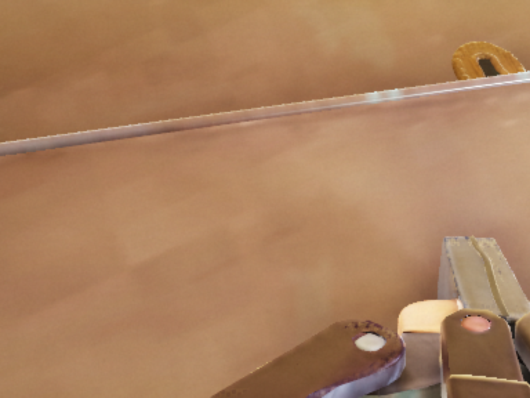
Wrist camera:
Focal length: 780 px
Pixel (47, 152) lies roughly four inches from the fingertips.
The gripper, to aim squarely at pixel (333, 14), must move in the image up.
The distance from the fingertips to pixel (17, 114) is seven inches.
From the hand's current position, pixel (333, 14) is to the left.
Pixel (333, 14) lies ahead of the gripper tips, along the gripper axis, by seven inches.
